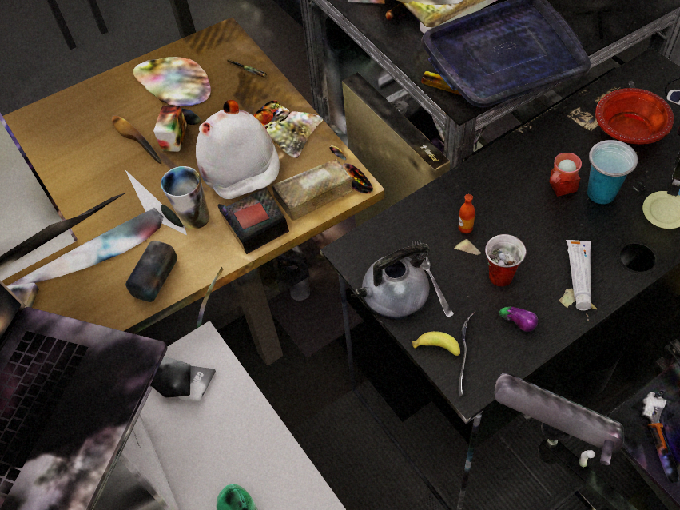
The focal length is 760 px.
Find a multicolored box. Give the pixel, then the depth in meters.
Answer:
(169,123), 1.812 meters

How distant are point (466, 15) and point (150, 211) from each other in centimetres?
89.0

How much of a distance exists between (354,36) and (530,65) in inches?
19.07

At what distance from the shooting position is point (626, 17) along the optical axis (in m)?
1.947

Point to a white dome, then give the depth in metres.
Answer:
[239, 151], 1.645 metres

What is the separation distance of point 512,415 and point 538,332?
0.221 m

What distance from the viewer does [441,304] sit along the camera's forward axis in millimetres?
1591

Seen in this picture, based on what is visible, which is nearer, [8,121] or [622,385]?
[8,121]

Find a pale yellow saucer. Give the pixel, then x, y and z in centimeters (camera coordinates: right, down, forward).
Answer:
[654,210], at (67.9, -9.6, 164.4)

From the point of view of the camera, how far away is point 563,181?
168.6 cm

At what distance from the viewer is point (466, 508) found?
82.14 inches

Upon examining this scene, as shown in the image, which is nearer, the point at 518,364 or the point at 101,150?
the point at 518,364

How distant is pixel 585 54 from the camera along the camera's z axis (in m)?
1.846

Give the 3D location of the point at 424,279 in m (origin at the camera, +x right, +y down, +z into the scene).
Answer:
(0.174, 0.050, 1.565)

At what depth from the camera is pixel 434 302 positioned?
62.82 inches

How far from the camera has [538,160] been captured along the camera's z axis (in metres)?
1.793

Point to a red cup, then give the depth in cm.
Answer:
(503,276), 156.0 cm

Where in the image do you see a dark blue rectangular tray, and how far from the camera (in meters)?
(484,49), 1.830 meters

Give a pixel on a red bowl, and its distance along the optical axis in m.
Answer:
[631, 116], 1.849 m

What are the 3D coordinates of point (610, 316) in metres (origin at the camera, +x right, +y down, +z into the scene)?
(0.554, 0.127, 1.561)

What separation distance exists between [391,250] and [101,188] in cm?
70.3

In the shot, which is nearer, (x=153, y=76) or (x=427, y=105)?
(x=427, y=105)

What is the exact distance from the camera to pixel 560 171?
1.661m
